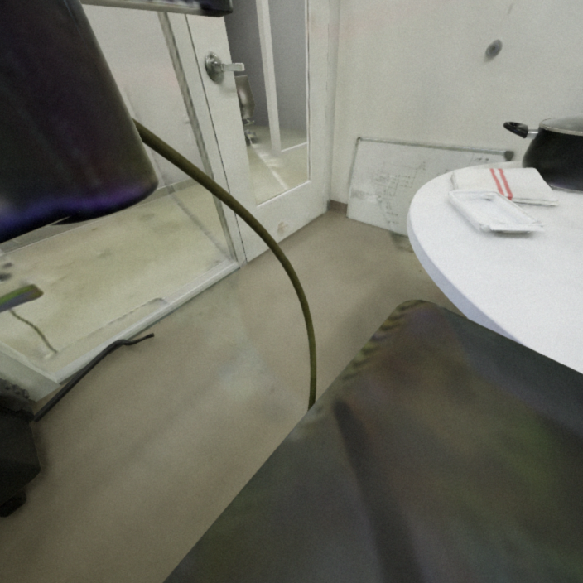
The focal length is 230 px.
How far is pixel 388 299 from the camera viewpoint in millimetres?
1266

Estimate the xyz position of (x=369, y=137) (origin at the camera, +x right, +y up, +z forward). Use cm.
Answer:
(55.4, 108.8, 152.2)

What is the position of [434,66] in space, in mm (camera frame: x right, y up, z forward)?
(761, 1195, 1128)

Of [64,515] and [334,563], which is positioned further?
[64,515]

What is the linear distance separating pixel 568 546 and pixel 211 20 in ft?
4.743

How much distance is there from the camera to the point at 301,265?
5.032 ft

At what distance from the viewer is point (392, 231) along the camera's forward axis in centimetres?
176.8

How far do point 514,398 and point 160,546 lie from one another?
98.2cm

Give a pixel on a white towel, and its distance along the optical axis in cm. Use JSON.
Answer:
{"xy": [525, 193], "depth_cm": 45.5}

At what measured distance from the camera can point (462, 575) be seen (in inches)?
3.70

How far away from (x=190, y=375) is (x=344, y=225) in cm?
154.7

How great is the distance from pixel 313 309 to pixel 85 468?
1066 mm

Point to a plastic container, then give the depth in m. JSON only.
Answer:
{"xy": [466, 201], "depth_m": 0.479}

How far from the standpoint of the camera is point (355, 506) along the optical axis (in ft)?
0.361

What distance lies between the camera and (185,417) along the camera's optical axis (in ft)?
2.979

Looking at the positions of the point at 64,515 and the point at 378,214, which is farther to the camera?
the point at 378,214

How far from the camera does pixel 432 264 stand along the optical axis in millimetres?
349

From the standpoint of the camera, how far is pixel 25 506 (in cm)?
76.0

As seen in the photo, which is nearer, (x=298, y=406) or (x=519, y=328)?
(x=519, y=328)
